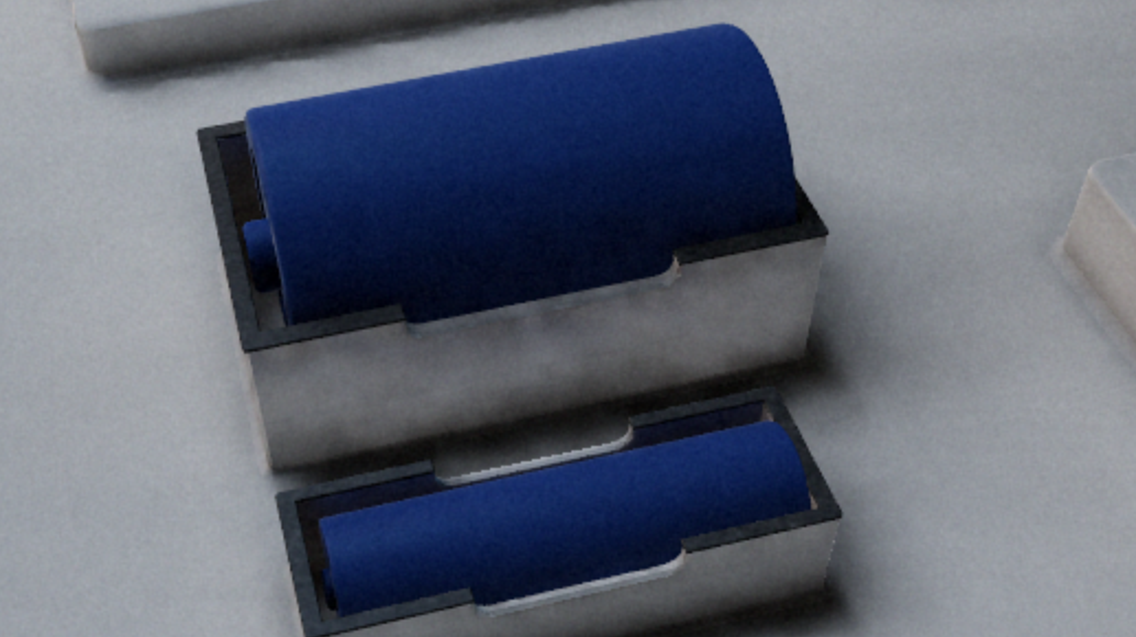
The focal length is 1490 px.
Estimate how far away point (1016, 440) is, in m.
0.171
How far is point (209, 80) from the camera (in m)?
0.222
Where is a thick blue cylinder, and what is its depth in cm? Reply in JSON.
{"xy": [359, 227], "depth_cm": 15.7}
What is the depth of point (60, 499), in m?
0.170
